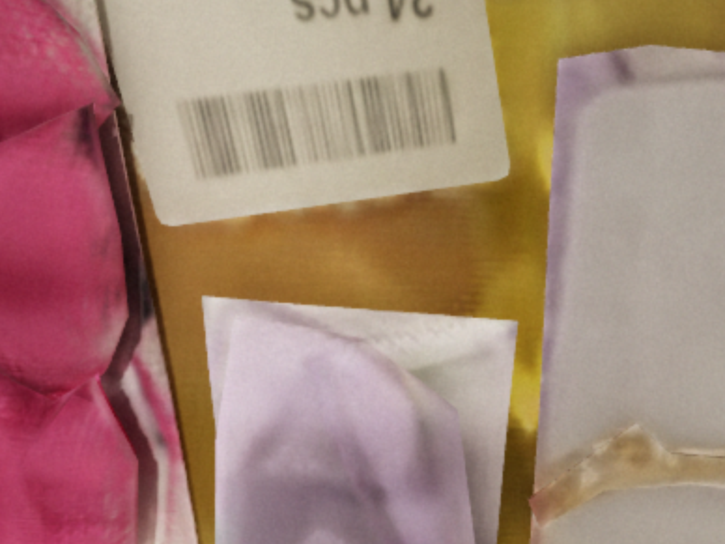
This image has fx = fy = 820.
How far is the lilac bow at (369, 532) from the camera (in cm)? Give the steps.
Real size ≈ 3.5 cm
Opposite edges: (214, 520), (496, 542)
Size in pixels = sqrt((496 - 214)^2 + (542 - 520)^2) = 283 px
Distance = focal length * real size / size in pixels = 820 * 3.5 / 283 = 10.1 cm
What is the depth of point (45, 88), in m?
0.10
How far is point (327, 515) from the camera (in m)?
0.10
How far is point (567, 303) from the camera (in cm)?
11.8
